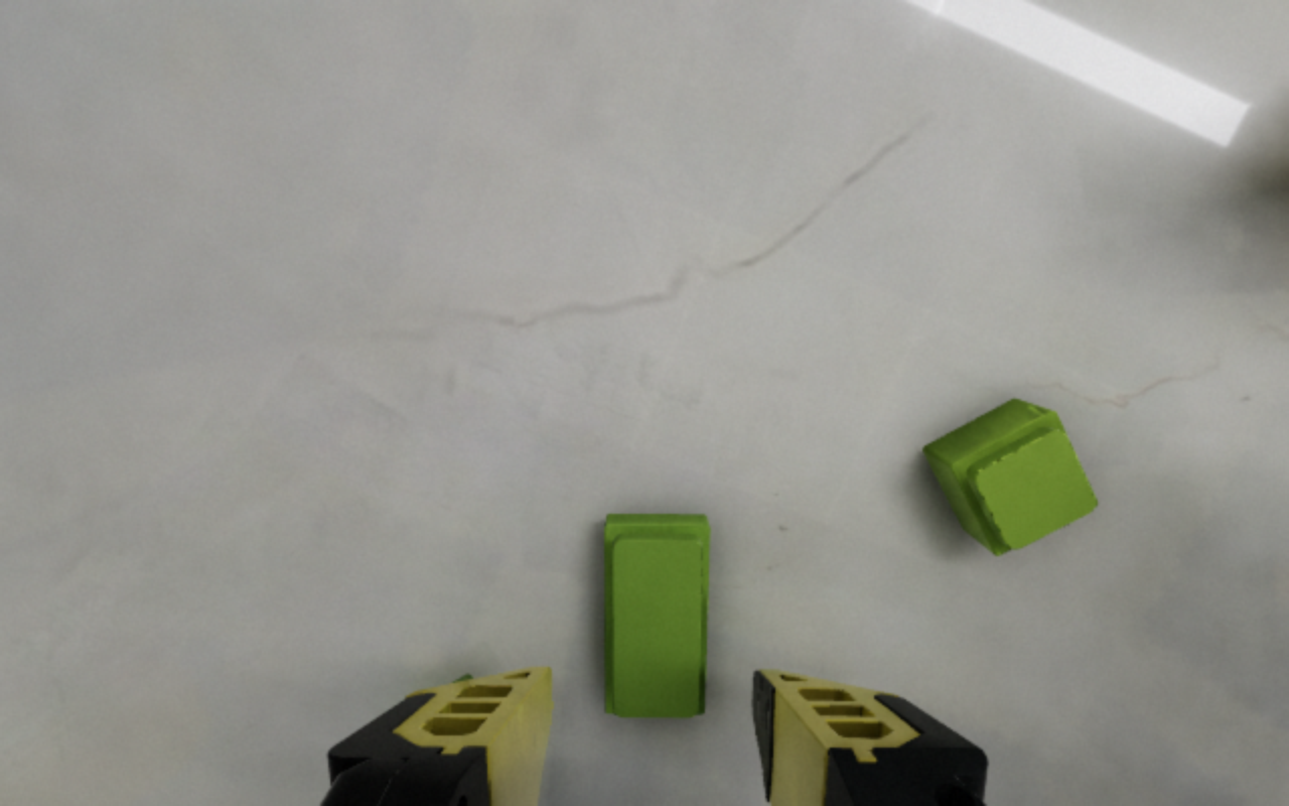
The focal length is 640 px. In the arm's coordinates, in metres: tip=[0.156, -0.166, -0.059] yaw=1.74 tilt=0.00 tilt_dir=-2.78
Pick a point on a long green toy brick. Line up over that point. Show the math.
Long green toy brick: at (639, 641)
Where the gripper would land: (651, 634)
Error right in the picture ≈ -0.003 m
Error up in the picture ≈ -0.002 m
Picture right, in the arm's axes = (cos(yaw), sin(yaw)) = (cos(1.74), sin(1.74)) = (-0.168, 0.986)
Picture up, in the arm's axes = (-sin(yaw), cos(yaw)) = (-0.986, -0.168)
Move = error right × picture right + error up × picture up = -0.003 × (-0.168, 0.986) + (-0.002) × (-0.986, -0.168) = (0.002, -0.003) m
Goal = tip + move = (0.156, -0.166) + (0.002, -0.003) = (0.158, -0.169) m
Distance to move = √(0.002² + (-0.003)²) = 0.004 m
Lined up already (within 0.02 m)? 0.004 < 0.02, so yes
